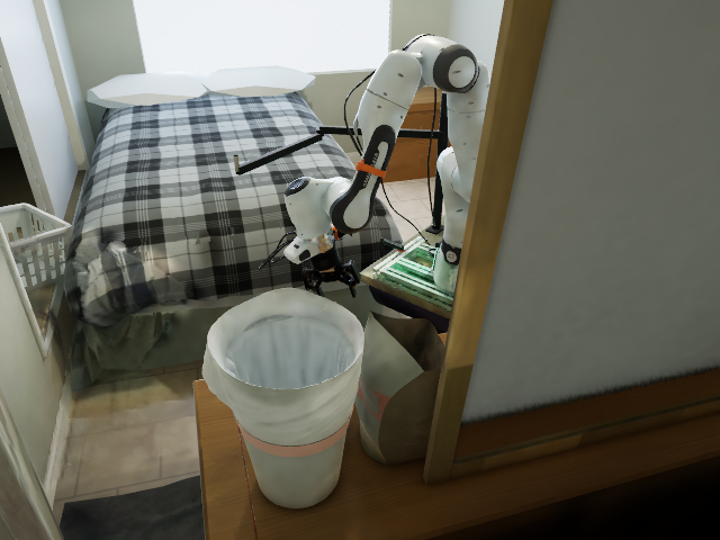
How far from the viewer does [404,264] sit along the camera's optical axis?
180.9 cm

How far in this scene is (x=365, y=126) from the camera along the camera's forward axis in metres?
1.285

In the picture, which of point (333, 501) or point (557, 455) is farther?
point (557, 455)

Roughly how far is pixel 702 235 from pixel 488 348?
359 millimetres

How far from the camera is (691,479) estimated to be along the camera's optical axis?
3.835 ft

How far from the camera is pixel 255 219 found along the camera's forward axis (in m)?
2.342

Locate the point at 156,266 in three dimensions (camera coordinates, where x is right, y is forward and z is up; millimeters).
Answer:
(-791, 2214, 15)

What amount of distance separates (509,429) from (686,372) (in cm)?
37.0

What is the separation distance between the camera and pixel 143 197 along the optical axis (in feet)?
7.724

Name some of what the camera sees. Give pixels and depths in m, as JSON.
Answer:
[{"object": "white bin", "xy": [323, 469], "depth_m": 0.949}]

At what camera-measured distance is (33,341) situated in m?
2.085

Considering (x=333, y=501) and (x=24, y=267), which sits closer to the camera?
(x=333, y=501)

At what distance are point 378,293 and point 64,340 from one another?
1.537m

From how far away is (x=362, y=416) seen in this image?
1.041 m

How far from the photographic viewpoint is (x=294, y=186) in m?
1.344

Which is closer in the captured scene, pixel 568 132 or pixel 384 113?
pixel 568 132

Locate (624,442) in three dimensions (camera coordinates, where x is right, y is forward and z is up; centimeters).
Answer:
(52.6, 112.9, -34.3)

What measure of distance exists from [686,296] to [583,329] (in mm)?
189
